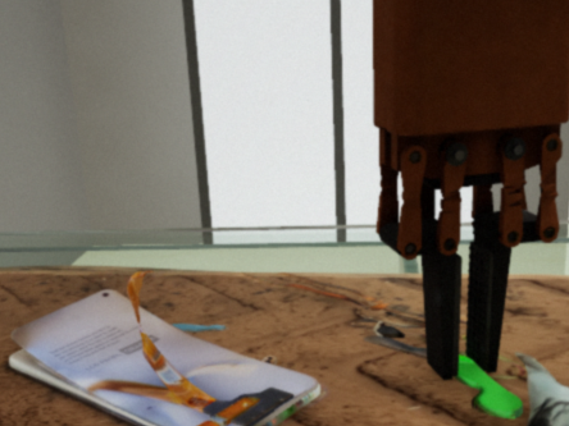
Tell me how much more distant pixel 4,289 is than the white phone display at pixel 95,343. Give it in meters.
0.123 meters.
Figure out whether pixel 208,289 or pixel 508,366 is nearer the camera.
Pixel 508,366.
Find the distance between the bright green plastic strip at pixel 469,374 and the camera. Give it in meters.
0.354 meters.
